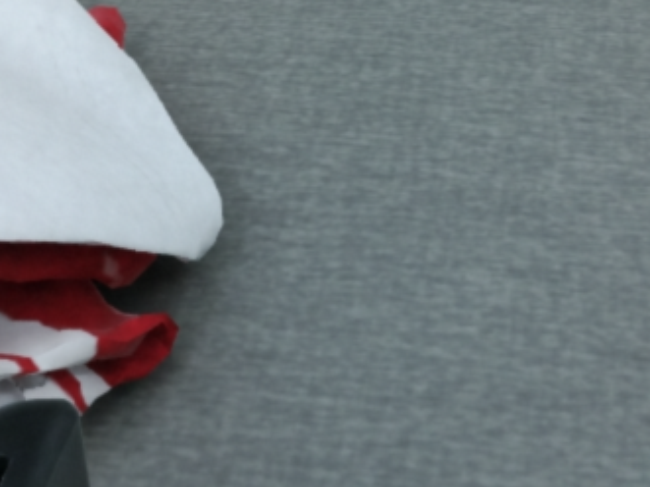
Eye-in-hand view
<question>Depth of the surface at (24,99) from the viewer in centimeters?</question>
<answer>Roughly 26.8 cm from the viewpoint.</answer>
<question>Give me the range from the camera to the surface at (387,427). Answer in centimeters.</question>
<answer>Around 25.4 cm.</answer>
<question>What's the range from the camera to the surface at (42,271) in centimeters?</question>
<answer>About 25.4 cm from the camera.</answer>
<question>Compute the depth of the surface at (191,315) in camera coordinates. Answer in centimeters.</question>
<answer>27.7 cm or so.</answer>
<question>Tell me the distance from the viewpoint to the surface at (107,228). Answer in centimeters.</question>
<answer>Around 24.7 cm.</answer>
